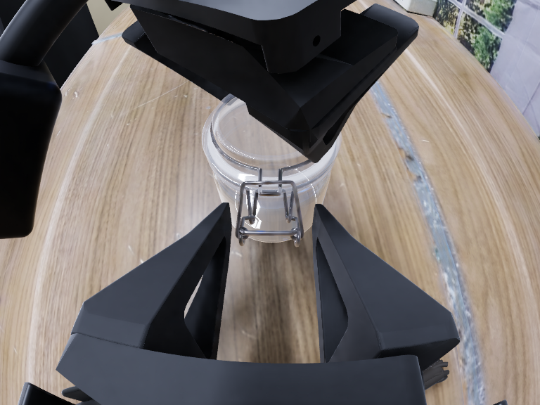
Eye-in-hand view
Is pixel 336,130 in excess of 100 millimeters from the lens?
Yes
How far into the scene is pixel 132,184, counting from the camera? Give it in mm.
235 millimeters
In terms of distance from the camera, by what margin does pixel 401,76 exceed pixel 489,271? Give it in mm.
134 millimeters
Nearer to camera: pixel 508,74, or pixel 408,157?
Pixel 408,157
how far pixel 508,74 from pixel 408,157
Give it in mm.
318 millimeters
Pixel 118,293 is how far from the camera? Give it in mm.
53 millimeters
